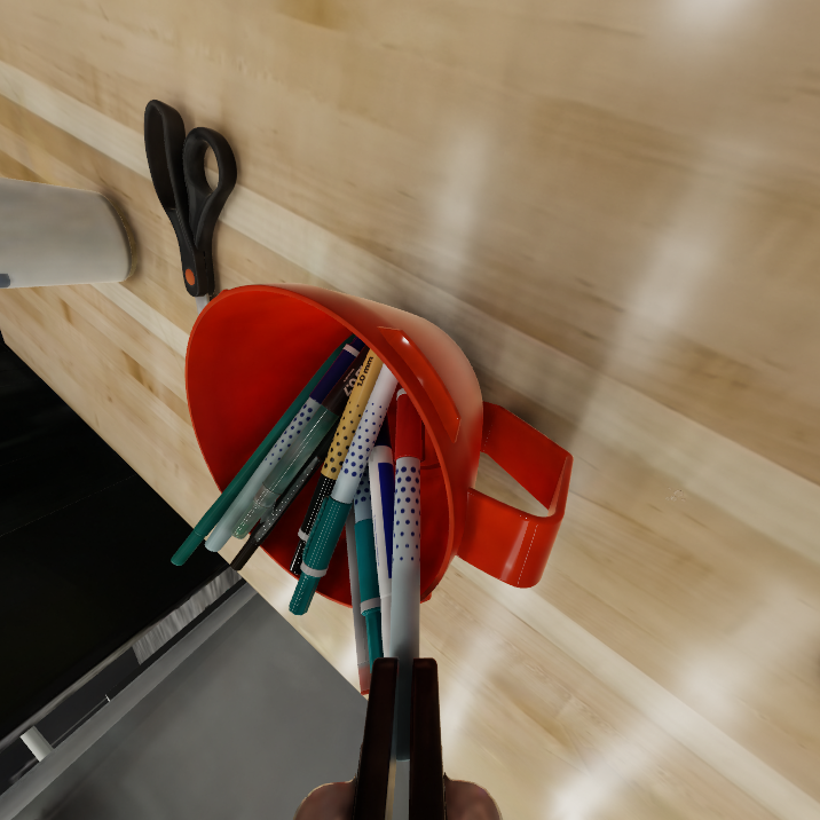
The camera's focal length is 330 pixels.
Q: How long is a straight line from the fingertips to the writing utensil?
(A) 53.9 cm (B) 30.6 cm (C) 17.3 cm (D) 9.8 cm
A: D
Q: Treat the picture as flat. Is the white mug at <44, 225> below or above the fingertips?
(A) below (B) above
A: B
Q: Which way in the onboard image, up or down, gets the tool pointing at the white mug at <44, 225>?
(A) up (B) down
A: A
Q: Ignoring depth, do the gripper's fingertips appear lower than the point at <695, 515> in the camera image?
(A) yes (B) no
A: A
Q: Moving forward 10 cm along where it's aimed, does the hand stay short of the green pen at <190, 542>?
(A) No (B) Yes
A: A
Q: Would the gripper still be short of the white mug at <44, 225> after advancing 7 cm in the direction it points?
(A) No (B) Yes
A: B
